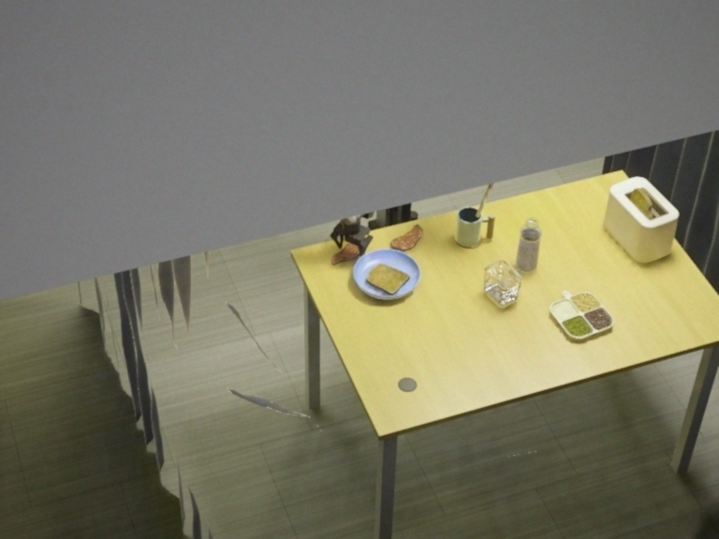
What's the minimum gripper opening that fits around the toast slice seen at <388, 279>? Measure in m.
0.12
